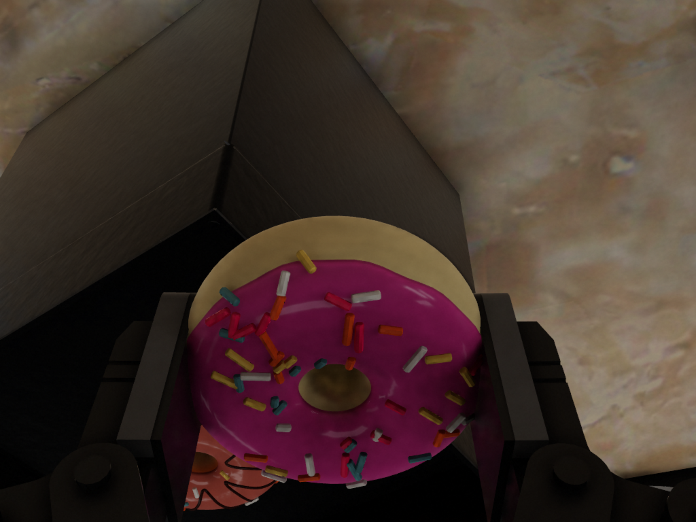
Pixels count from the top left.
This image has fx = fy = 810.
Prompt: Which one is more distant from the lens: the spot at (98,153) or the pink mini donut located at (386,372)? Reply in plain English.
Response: That's the spot at (98,153).

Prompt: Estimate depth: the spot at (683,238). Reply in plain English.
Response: That's 40.9 cm.

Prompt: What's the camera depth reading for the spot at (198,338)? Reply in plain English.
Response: Looks like 13.4 cm.

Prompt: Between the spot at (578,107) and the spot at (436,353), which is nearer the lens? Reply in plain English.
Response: the spot at (436,353)

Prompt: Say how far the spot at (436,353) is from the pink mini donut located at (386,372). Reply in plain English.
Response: Estimated: 0.9 cm.

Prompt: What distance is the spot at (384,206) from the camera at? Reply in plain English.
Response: It's about 28.9 cm away.

